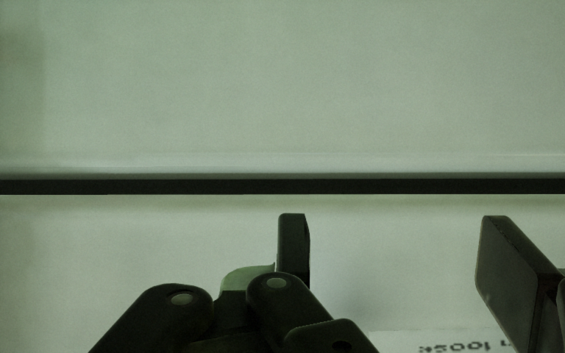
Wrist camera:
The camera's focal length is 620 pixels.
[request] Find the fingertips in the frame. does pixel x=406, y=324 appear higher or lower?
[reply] Lower
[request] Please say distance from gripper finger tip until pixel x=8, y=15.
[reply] 8.8 inches
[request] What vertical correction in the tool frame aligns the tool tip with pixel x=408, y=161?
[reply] Down 0.5 inches
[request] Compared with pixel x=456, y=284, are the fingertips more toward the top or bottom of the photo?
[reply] Top
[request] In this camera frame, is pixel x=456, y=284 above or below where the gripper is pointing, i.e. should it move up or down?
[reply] Down
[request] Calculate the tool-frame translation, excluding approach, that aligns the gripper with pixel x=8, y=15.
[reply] Left 6.2 inches, then up 2.0 inches
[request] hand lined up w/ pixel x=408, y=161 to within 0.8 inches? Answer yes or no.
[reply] No
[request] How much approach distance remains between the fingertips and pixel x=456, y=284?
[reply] 3.4 inches
